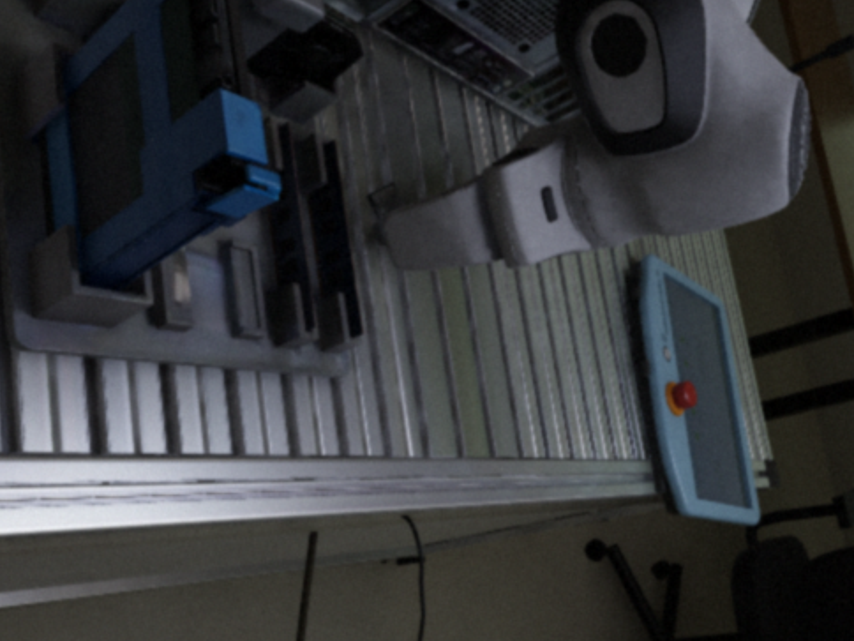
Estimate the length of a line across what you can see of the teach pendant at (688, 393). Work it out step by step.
Actual size ≈ 30.1 cm
Edges: (667, 263), (710, 520)
Size in the image = √((710 − 667)² + (520 − 263)²) = 261 px
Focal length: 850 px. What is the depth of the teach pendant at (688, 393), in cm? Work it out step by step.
Depth = focal length × actual size / size in the image = 850 × 30.1 / 261 = 98.0 cm
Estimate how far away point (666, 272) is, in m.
0.975
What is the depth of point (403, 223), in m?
0.533
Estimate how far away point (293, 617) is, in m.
1.459
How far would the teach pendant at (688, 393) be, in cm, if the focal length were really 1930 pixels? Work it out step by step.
Depth = focal length × actual size / size in the image = 1930 × 30.1 / 261 = 222.6 cm
